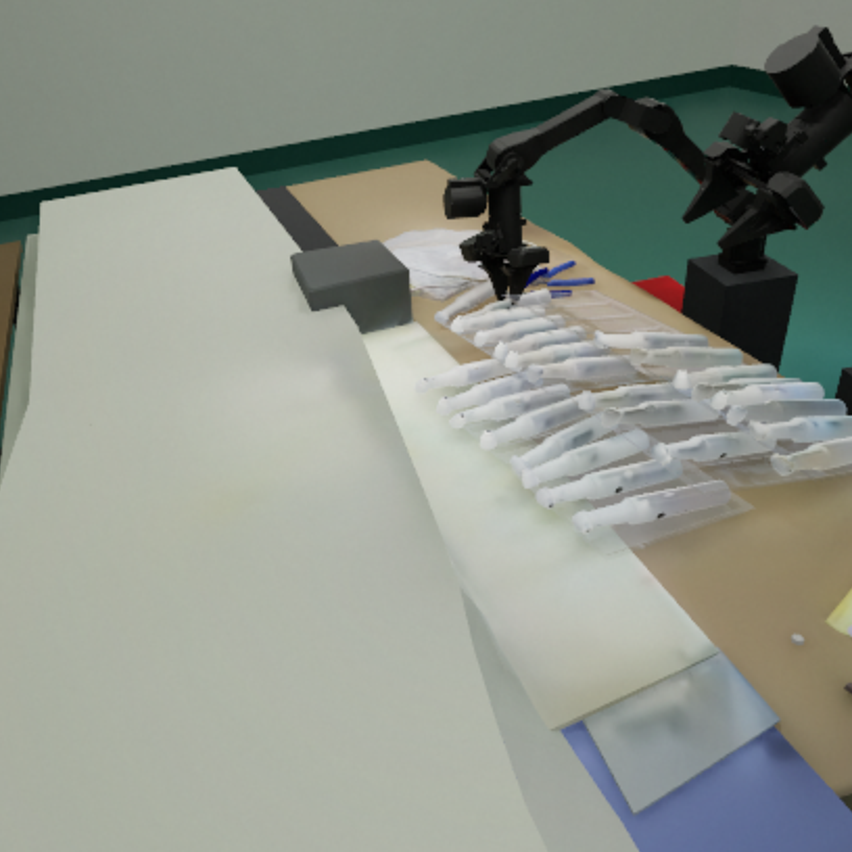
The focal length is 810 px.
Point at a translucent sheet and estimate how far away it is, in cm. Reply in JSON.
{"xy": [665, 729], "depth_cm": 71.6}
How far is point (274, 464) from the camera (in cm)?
100.8
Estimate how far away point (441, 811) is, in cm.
59.8
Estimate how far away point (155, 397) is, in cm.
118.2
